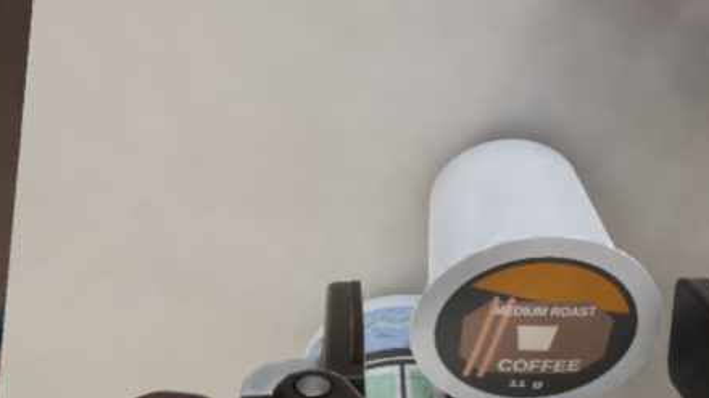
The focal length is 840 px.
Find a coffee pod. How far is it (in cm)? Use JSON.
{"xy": [545, 274], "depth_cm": 16.1}
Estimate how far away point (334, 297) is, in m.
0.15
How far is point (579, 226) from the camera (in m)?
0.17
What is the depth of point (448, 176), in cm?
19.5
